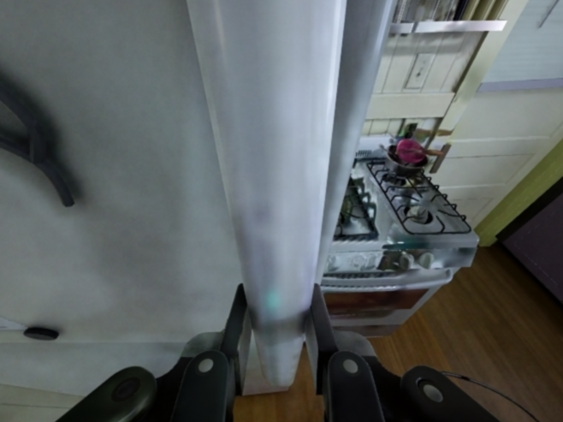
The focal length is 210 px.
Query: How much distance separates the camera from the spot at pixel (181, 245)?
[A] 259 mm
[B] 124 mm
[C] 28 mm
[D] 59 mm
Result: B
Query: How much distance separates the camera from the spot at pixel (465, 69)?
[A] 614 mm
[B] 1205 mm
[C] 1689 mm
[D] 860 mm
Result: D
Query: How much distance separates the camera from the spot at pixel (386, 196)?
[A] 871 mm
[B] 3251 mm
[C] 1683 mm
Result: A
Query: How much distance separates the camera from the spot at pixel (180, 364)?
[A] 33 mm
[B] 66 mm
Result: B
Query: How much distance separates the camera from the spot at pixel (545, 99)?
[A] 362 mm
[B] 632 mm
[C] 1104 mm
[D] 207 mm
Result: C
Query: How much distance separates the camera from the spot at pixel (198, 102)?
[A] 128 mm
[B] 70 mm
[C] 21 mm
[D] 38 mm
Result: B
